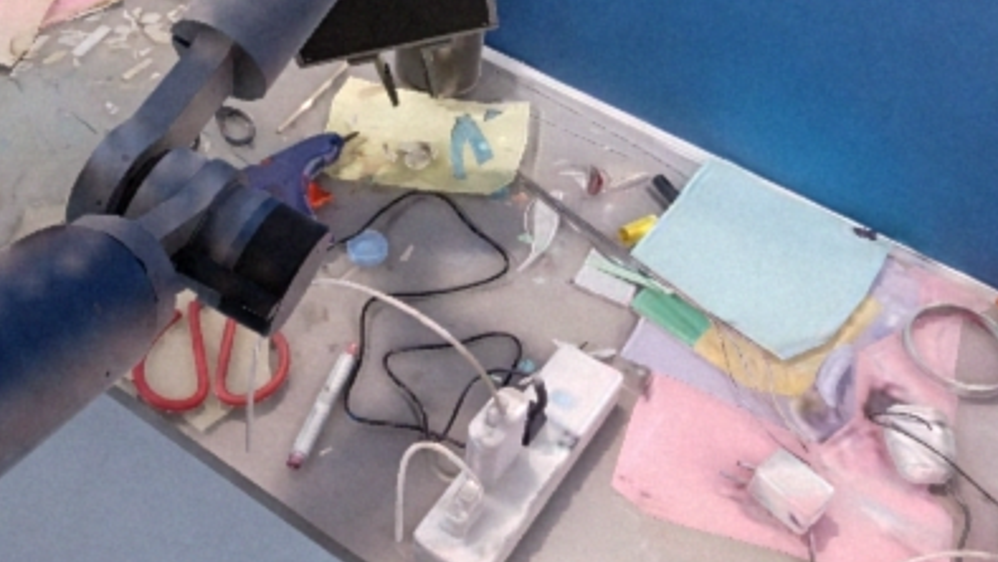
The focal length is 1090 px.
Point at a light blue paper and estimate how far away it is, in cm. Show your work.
Pixel: (725, 229)
Opposite edges: (679, 197), (850, 311)
Size in the image = √((850 - 679)² + (311 - 197)²) = 206 px
True size ≈ 17.2 cm
Distance from the camera = focal length × true size / size in the image = 1090 × 17.2 / 206 = 91.0 cm
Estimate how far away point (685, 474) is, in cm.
78.0
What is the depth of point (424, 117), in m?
1.019
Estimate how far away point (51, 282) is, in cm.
37.9
